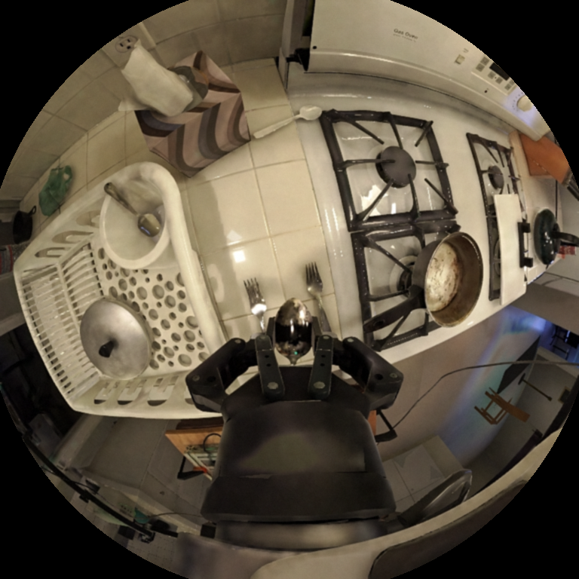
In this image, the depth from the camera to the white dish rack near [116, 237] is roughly 0.202 meters.
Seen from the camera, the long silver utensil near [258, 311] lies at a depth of 0.329 meters.
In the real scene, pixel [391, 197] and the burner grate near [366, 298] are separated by 0.200 meters, point to point.
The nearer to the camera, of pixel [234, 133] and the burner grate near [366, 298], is pixel [234, 133].
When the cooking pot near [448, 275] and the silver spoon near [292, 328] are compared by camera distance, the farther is the cooking pot.
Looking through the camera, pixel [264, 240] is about 0.309 meters away.
